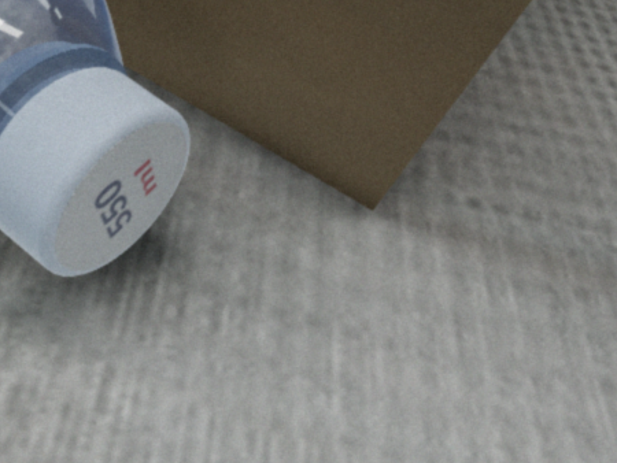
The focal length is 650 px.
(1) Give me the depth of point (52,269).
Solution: Estimated at 4.1 inches.
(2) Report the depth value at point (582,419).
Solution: 5.4 inches.
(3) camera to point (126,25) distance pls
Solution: About 6.4 inches.
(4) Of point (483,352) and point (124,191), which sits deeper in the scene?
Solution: Point (483,352), it's more distant.
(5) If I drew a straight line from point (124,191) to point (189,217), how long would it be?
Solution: Straight line: 1.5 inches.
